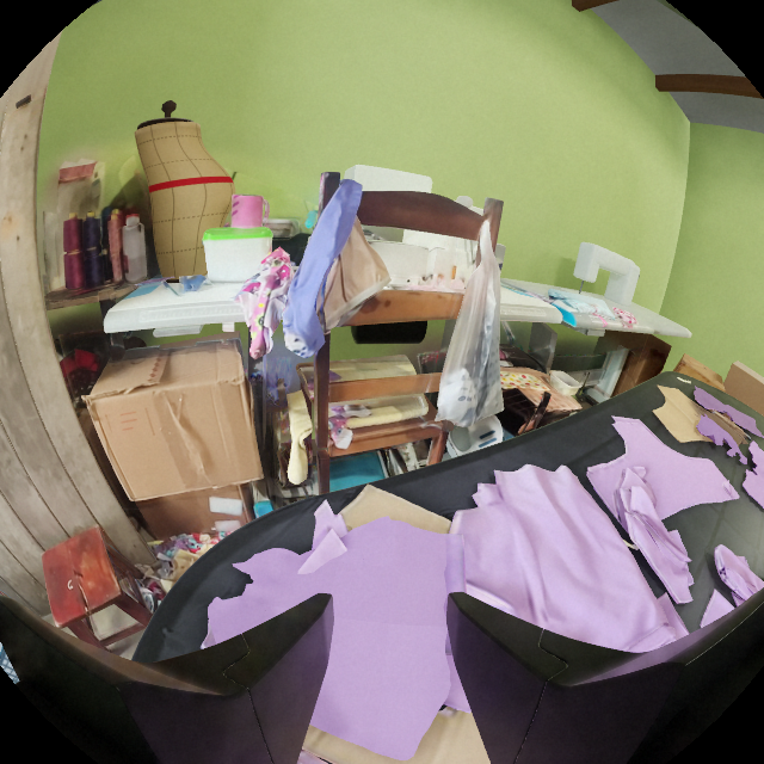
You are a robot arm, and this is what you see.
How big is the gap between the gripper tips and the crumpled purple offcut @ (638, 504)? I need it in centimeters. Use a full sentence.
Right now, the crumpled purple offcut @ (638, 504) is 30.4 cm from the gripper tips.
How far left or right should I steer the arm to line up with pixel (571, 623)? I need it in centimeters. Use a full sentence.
The horizontal offset in the image from the tool tip to pixel (571, 623) is 12.0 cm right.
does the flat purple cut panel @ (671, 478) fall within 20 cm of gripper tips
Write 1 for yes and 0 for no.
0
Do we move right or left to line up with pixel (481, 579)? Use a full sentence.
Horizontally, pixel (481, 579) is offset from the gripper to the right.
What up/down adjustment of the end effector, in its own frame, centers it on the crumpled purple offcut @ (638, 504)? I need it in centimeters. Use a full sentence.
In the end effector's frame, the vertical correction needed to align with the crumpled purple offcut @ (638, 504) is 3.5 cm down.
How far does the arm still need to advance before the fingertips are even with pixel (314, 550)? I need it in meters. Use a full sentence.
Only counting the approach direction, pixel (314, 550) is forward of the fingertip plane by 0.123 m.
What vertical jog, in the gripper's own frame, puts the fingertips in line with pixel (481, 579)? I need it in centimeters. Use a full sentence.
The up/down offset of pixel (481, 579) from the tool axis, in the gripper frame, is 5.3 cm down.
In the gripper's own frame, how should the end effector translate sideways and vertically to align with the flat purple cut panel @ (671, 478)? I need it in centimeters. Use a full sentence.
To line the gripper up with the flat purple cut panel @ (671, 478) in its own frame, it should move 37.8 cm right and 3.3 cm down.
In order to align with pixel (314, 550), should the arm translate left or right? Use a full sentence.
The lateral correction needed for pixel (314, 550) is to the left.
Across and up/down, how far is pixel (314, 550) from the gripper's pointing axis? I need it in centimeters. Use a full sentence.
To center pixel (314, 550) on the tool axis, the gripper moves 4.7 cm left and 3.2 cm down.
